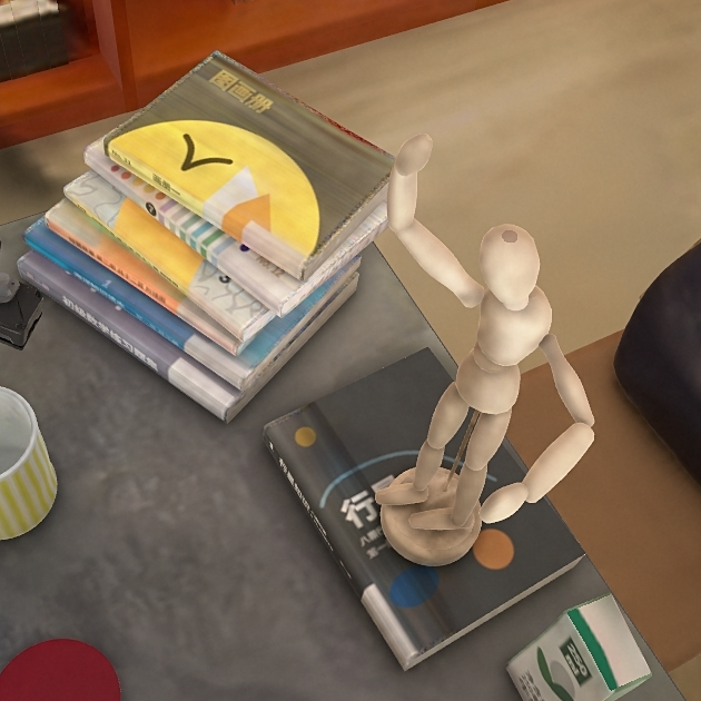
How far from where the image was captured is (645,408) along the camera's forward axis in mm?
1183

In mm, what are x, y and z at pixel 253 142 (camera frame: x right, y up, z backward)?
(-81, 173, -803)

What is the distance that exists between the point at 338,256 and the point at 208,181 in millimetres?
121

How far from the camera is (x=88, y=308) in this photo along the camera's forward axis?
796 millimetres

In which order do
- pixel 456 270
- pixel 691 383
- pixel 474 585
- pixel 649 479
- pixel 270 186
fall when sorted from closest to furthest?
pixel 456 270, pixel 474 585, pixel 270 186, pixel 691 383, pixel 649 479

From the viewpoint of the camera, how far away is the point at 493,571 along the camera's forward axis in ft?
2.310

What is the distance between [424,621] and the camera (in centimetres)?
67.9

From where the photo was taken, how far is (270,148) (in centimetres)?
80.2

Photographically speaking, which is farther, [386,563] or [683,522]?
[683,522]

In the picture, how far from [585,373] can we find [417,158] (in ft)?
2.837

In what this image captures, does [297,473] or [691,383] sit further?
[691,383]

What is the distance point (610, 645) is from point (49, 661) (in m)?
0.377

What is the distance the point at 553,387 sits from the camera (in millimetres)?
1233

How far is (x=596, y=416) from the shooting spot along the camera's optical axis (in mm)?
1217

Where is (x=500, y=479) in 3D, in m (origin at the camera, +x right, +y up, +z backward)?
(0.117, -0.100, -0.748)

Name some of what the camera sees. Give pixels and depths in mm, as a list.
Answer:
- yellow striped white mug [3,482]: 636 mm
- yellow book [189,268]: 771 mm
- orange book [141,277]: 781 mm

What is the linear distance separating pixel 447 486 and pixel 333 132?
1.052ft

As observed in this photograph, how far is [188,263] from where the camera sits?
77.4 centimetres
